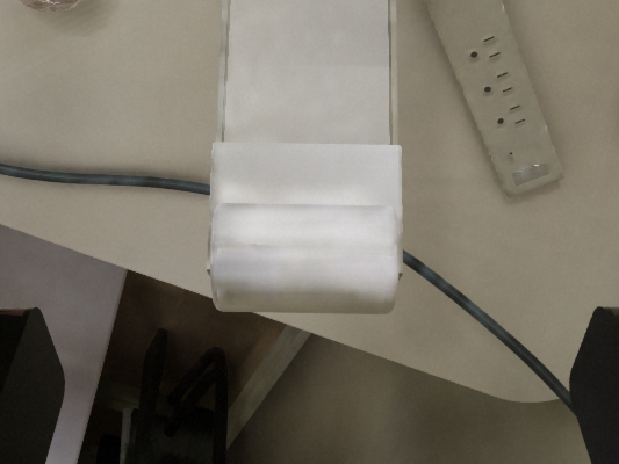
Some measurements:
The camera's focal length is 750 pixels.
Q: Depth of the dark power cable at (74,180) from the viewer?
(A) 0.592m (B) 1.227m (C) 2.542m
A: (A)
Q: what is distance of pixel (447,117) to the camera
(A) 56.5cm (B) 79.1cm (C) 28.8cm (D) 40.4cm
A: (A)
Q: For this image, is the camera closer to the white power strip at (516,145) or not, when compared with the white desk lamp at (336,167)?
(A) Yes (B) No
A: (B)
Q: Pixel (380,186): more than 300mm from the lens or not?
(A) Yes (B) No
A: (B)
